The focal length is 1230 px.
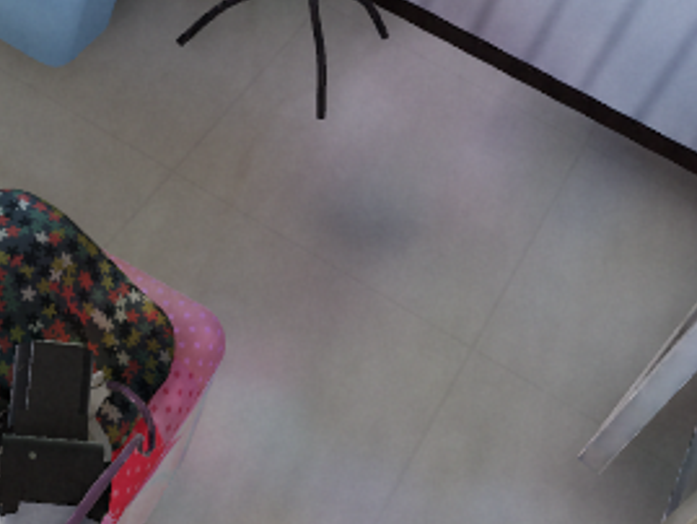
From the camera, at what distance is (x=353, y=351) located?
204.6cm

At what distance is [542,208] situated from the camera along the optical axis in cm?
236.8

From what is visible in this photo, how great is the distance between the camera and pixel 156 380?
1269 mm

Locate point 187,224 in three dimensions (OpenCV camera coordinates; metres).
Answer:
(-0.276, -0.064, 2.105)

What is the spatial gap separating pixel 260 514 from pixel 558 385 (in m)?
0.588

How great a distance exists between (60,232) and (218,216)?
2.651ft

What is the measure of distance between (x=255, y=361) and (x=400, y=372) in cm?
24.3

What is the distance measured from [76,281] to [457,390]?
907 millimetres

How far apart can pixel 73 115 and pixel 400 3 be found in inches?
30.29

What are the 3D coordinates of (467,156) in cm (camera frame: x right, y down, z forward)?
(22.5, -20.2, 239.7)

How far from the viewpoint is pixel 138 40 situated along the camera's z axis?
234.3 cm

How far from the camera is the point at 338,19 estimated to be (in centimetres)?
253.9

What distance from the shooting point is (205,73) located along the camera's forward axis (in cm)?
233.8

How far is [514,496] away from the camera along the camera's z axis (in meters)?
1.970

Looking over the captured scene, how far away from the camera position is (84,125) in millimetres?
2173

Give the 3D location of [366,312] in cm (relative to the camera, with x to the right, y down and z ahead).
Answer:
(2.9, 8.4, 210.2)

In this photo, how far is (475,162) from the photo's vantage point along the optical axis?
2.394 meters
